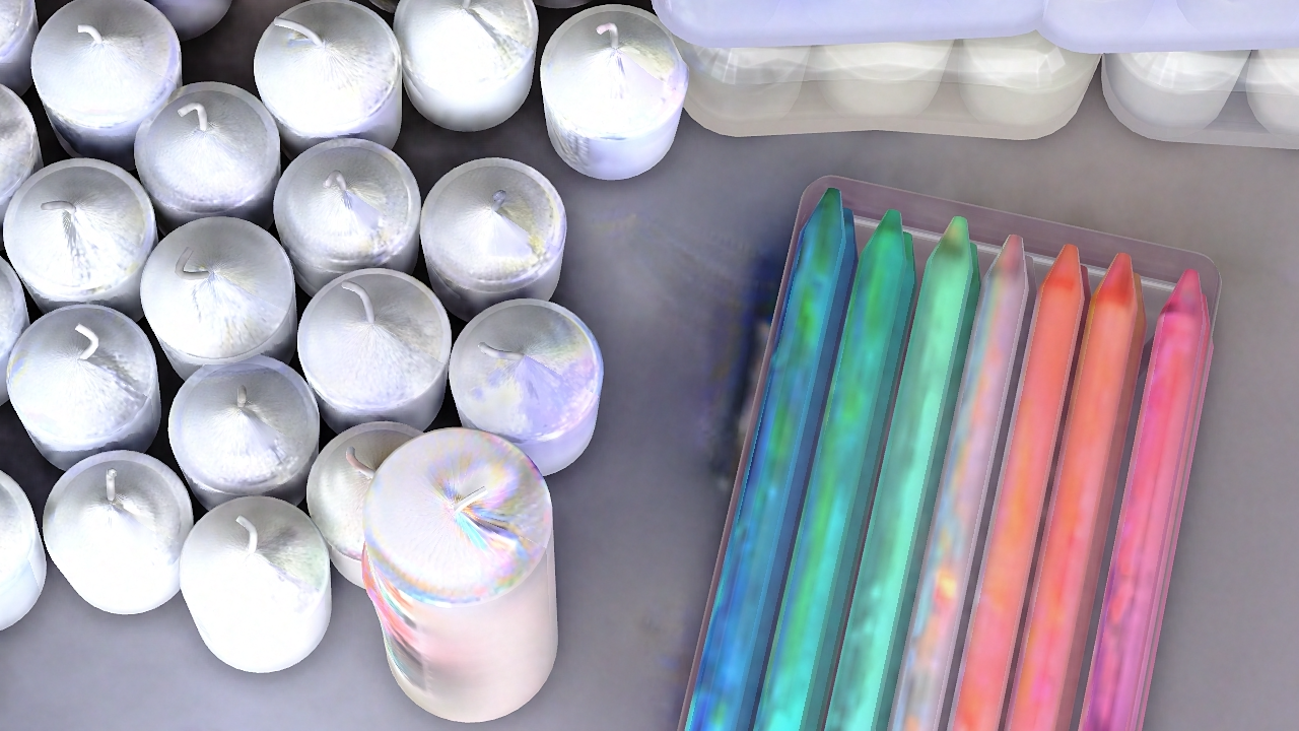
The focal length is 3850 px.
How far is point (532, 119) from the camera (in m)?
1.035
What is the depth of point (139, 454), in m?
0.967
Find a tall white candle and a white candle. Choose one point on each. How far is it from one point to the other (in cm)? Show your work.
Tall white candle: at (425, 563), depth ≈ 88.4 cm
White candle: at (205, 276), depth ≈ 96.7 cm
Difference in the image plane ≈ 9.1 cm
Depth difference = 96.7 − 88.4 = 8.3 cm
Total distance = √(difference in the image plane² + depth difference²) = √(9.1² + 8.3²) = 12.3 cm
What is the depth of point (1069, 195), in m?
1.029
